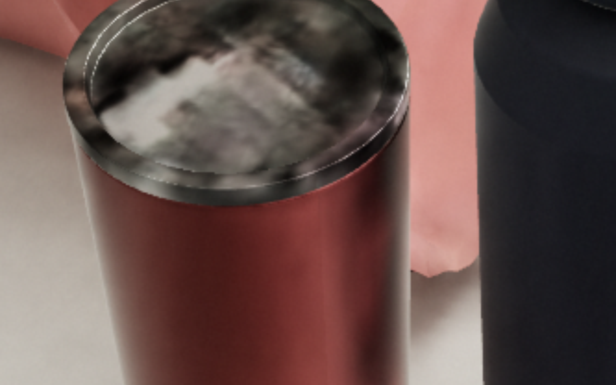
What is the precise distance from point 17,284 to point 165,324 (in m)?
0.153

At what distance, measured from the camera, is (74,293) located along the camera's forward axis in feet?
2.161

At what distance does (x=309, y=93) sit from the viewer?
0.508 meters

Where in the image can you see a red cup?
[243,113]

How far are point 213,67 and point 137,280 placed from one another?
0.181 ft

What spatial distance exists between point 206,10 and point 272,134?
50 mm

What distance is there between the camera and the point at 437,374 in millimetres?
628

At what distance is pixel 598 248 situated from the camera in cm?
47.1

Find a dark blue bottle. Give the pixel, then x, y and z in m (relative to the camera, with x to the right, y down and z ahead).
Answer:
(607,50), at (0.063, -0.030, 0.444)

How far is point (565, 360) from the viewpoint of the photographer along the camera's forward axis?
0.502 meters

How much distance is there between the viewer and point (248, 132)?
49.9 centimetres

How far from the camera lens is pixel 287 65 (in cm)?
51.6

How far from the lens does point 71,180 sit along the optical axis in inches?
27.41

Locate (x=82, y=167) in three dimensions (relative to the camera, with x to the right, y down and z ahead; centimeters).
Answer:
(-5.5, -0.6, 51.0)

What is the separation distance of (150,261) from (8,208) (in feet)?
0.628

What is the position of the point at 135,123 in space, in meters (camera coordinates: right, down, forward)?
(-0.041, -0.017, 0.502)
